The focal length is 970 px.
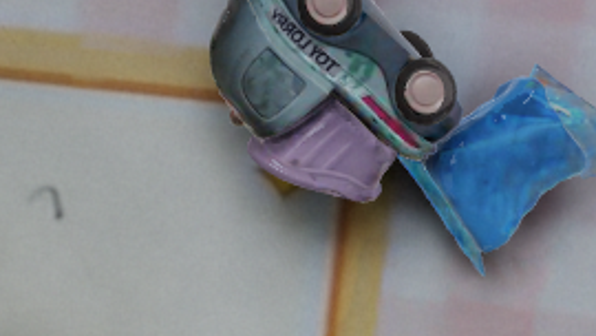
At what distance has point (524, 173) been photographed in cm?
23.6

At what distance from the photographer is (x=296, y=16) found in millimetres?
212

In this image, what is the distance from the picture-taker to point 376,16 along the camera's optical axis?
0.701 feet

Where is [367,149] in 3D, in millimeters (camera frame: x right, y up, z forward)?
(16, 4, 222)

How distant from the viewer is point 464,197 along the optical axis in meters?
0.238

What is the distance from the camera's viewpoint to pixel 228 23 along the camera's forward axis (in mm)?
220

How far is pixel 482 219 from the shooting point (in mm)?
239

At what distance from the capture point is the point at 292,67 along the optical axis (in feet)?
0.703

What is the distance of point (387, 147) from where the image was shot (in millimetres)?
220

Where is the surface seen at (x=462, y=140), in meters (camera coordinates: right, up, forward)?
(0.040, 0.007, 0.236)
